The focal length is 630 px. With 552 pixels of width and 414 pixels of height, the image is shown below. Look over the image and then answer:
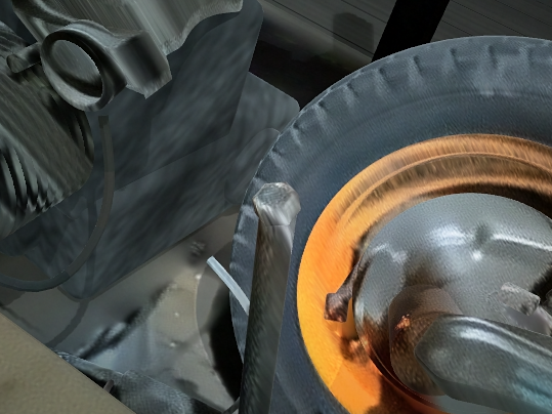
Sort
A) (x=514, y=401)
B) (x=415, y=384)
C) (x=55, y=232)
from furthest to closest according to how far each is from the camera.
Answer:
(x=55, y=232), (x=415, y=384), (x=514, y=401)

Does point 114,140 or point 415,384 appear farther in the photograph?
point 114,140

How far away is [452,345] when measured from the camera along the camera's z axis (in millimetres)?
349

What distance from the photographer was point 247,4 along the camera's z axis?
0.558 m

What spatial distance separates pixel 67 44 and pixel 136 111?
0.325 feet

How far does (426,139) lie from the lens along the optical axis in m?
0.433

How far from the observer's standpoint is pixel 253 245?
0.471 metres

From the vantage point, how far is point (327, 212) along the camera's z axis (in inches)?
17.94

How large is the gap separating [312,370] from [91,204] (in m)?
0.223

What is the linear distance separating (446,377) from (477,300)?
0.290ft

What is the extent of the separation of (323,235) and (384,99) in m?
0.107

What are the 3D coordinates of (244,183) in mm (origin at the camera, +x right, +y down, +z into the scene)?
(-36, -26, 705)

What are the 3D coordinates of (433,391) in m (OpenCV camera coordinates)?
(0.094, 0.110, 0.378)

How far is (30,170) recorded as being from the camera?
418 millimetres

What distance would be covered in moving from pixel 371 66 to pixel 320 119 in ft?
0.168

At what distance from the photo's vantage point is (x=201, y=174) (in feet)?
2.052

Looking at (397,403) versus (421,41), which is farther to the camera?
(421,41)

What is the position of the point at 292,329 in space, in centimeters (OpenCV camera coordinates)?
(1.3, 9.5, 48.7)

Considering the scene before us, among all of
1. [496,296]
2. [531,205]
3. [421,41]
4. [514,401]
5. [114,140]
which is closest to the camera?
[514,401]

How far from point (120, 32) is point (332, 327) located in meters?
0.273

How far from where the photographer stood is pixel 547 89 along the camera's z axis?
15.71 inches

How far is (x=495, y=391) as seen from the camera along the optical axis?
1.121ft

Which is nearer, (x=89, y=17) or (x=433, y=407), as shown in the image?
(x=89, y=17)
